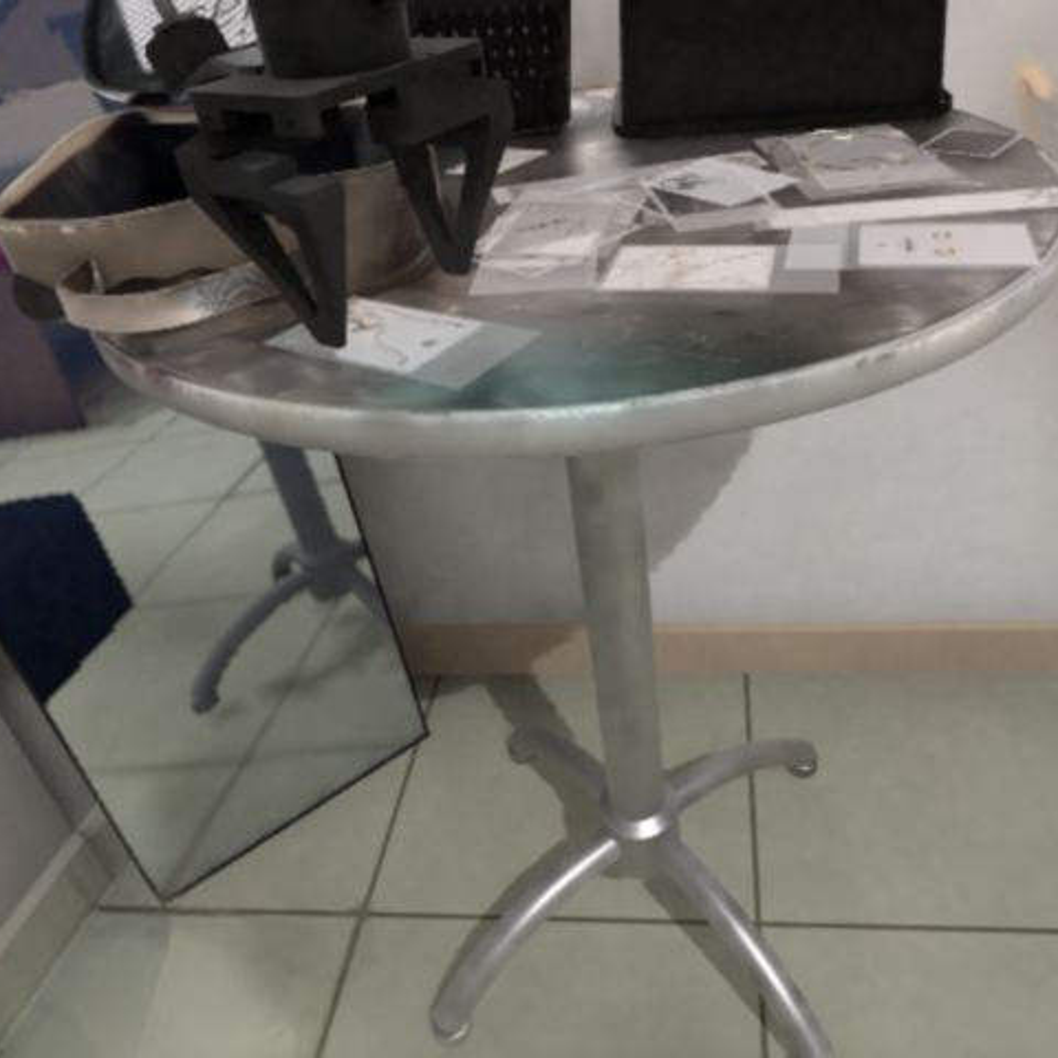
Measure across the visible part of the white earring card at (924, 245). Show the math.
Real size ≈ 12.0 cm
Endpoints: (789, 245), (1035, 245)
Size in the image = 1035 − 789 = 246 px
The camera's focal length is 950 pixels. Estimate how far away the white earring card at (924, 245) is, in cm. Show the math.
Distance = focal length × real size ÷ size in the image = 950 × 12.0 ÷ 246 = 46.3 cm
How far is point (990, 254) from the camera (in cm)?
46.2
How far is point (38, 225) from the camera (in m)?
0.448
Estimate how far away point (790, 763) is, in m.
1.132
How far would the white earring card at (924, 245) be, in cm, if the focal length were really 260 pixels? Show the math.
Distance = focal length × real size ÷ size in the image = 260 × 12.0 ÷ 246 = 12.7 cm
